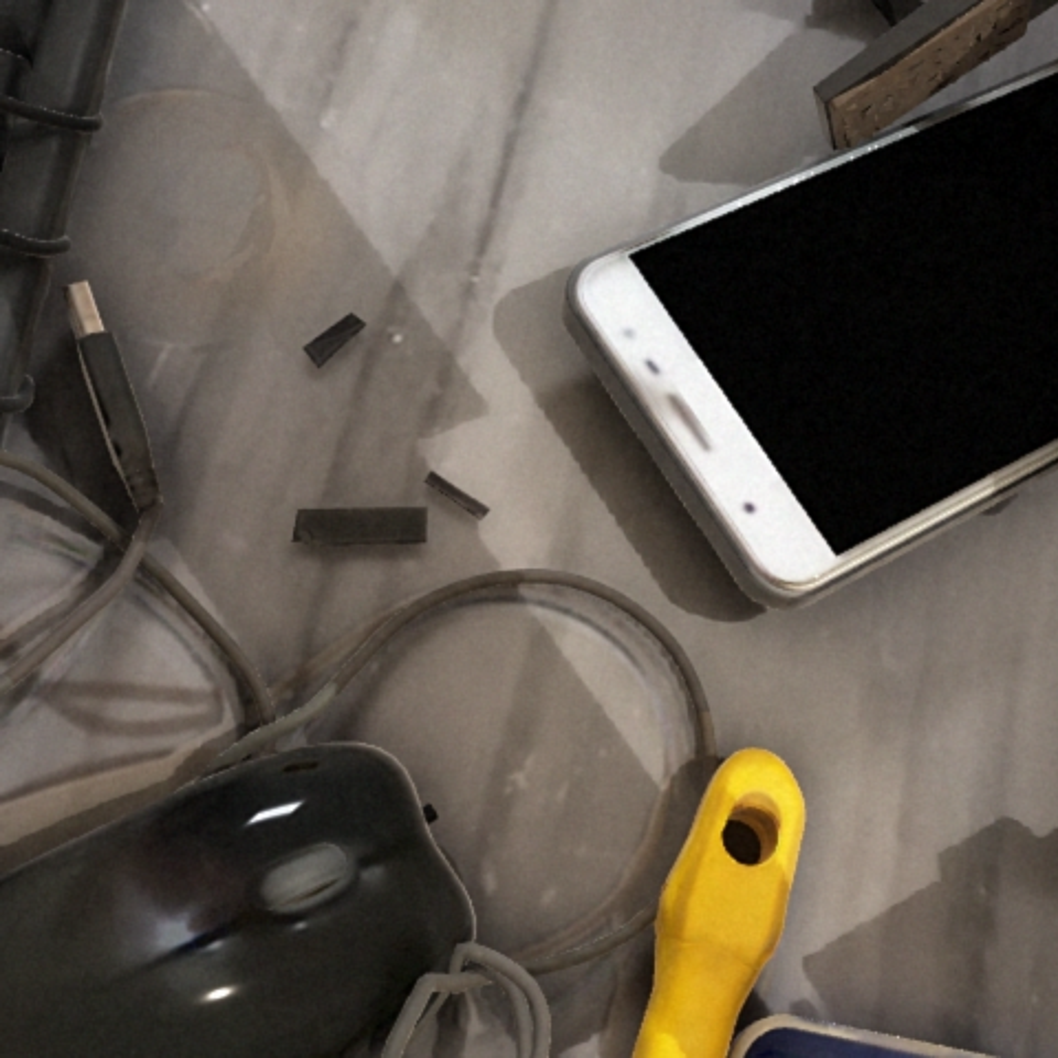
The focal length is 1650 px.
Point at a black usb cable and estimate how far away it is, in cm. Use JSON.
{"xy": [117, 433], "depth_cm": 29.3}
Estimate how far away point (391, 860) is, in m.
0.269
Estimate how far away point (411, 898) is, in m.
0.268
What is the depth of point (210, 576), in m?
0.303
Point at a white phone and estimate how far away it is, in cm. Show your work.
Position in the image: (979, 274)
Edges: (866, 138), (1049, 475)
Apparent size = √((1049 - 866)² + (475 - 138)²) = 383 px
Actual size ≈ 7.9 cm
Depth = focal length · actual size / apparent size = 1650 · 7.9 / 383 = 34.0 cm
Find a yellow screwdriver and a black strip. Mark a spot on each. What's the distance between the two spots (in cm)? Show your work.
Yellow screwdriver: pixel (724, 900), depth ≈ 28.7 cm
Black strip: pixel (340, 521), depth ≈ 31.0 cm
Gap across the image ≈ 9.7 cm
Depth gap = 31.0 - 28.7 = 2.3 cm
Straight-line distance = √(gap across the image² + depth gap²) = √(9.7² + 2.3²) = 10.0 cm
